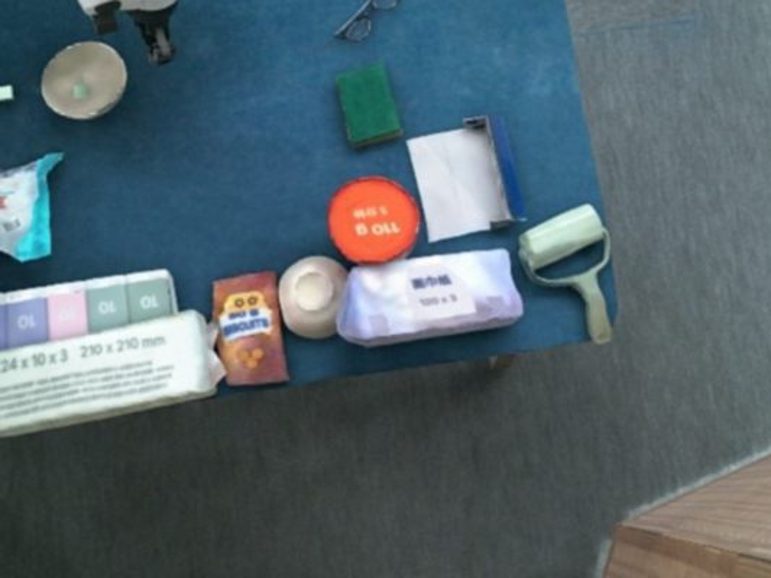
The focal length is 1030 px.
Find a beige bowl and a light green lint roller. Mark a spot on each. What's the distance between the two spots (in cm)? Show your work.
Beige bowl: pixel (64, 77), depth ~ 147.6 cm
Light green lint roller: pixel (556, 233), depth ~ 142.5 cm
Gap in the image plane ~ 73.7 cm
Depth gap = 147.6 - 142.5 = 5.1 cm
Straight-line distance = sqrt(gap in the image plane**2 + depth gap**2) = sqrt(73.7**2 + 5.1**2) = 73.9 cm
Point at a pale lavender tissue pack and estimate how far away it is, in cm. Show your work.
Position in the image: (446, 287)
Opposite edges: (338, 310), (513, 283)
Apparent size = sqrt((513 - 338)**2 + (310 - 283)**2) = 177 px
Actual size ~ 23.2 cm
Distance from the camera = focal length * actual size / apparent size = 1030 * 23.2 / 177 = 135.0 cm
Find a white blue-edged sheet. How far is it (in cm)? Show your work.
Position in the image: (473, 199)
Opposite edges: (455, 130), (477, 231)
Apparent size = sqrt((477 - 455)**2 + (231 - 130)**2) = 103 px
Actual size ~ 15.4 cm
Distance from the camera = focal length * actual size / apparent size = 1030 * 15.4 / 103 = 154.0 cm
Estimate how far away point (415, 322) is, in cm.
133.9
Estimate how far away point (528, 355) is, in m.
2.203
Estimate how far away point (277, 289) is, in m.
1.432
